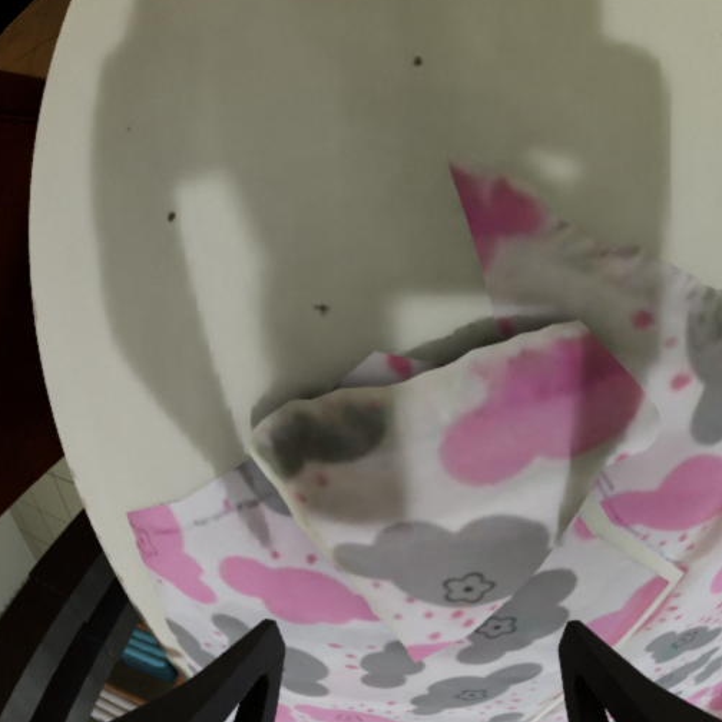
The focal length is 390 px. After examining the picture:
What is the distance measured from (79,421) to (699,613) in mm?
254

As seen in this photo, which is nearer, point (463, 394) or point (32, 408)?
point (463, 394)

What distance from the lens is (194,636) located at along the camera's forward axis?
132 millimetres

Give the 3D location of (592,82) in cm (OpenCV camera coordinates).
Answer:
(4.3, -5.9, 5.5)

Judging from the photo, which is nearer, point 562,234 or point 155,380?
point 562,234

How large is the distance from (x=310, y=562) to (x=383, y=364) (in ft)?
0.211

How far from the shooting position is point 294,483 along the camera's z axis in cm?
8.9

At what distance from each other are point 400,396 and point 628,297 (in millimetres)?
53

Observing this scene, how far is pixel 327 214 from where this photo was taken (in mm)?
73

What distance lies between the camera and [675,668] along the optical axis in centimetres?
11.3

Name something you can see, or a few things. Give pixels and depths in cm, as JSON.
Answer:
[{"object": "small cloud fabric offcut", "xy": [473, 496], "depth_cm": 8.2}]

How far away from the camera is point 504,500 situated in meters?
0.081

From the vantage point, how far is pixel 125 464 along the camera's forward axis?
4.10 inches

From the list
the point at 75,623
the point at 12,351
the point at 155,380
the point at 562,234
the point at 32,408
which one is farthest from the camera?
the point at 32,408

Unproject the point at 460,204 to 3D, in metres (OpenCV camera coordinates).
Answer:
(0.018, -0.031, 0.069)

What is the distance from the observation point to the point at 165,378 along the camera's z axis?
9.1 centimetres

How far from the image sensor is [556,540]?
0.086m

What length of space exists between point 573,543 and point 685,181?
100 millimetres
